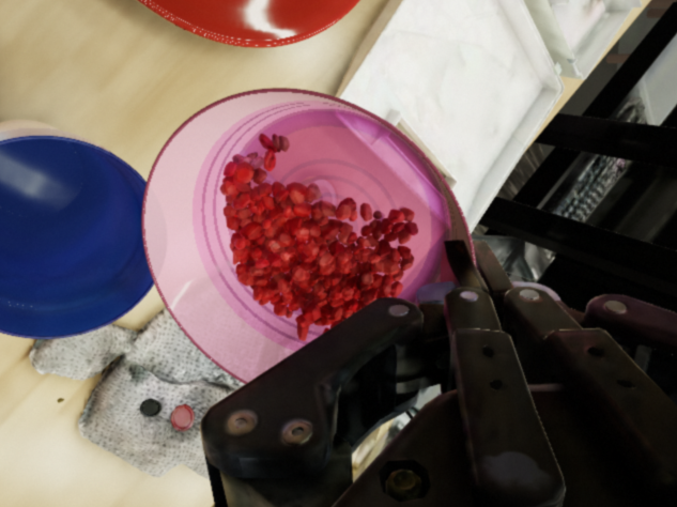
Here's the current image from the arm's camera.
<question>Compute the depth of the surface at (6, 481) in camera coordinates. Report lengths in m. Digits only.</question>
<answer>0.376</answer>
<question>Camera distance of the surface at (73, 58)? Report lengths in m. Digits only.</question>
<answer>0.314</answer>
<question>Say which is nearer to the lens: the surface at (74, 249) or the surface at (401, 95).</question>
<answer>surface at (74, 249)</answer>
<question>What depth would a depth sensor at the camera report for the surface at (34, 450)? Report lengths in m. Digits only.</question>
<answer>0.380</answer>
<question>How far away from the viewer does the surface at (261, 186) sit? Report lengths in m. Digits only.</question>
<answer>0.200</answer>
